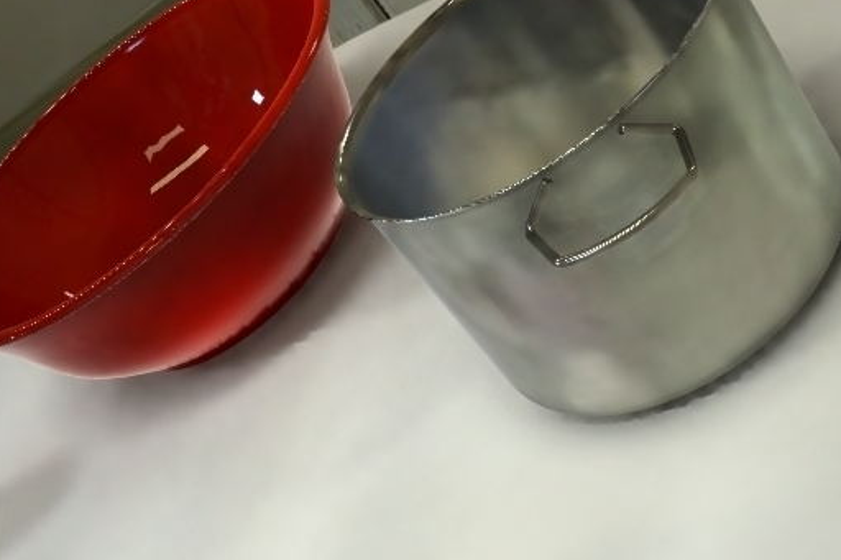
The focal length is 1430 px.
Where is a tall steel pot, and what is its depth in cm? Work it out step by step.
Position in the image: (657, 224)
Endpoints: (452, 314), (765, 24)
Span in pixels = √((765 - 452)² + (314 - 24)²) = 427 px
Physical span ≈ 8.5 cm
Depth = focal length × physical span / span in pixels = 1430 × 8.5 / 427 = 28.5 cm
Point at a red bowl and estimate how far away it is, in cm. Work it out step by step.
Position in the image: (133, 281)
Endpoints: (16, 356), (329, 42)
Span in pixels = √((329 - 16)² + (356 - 42)²) = 443 px
Physical span ≈ 12.6 cm
Depth = focal length × physical span / span in pixels = 1430 × 12.6 / 443 = 40.7 cm
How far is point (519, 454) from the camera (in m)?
0.326
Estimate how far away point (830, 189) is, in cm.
30.0
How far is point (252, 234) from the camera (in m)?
0.397
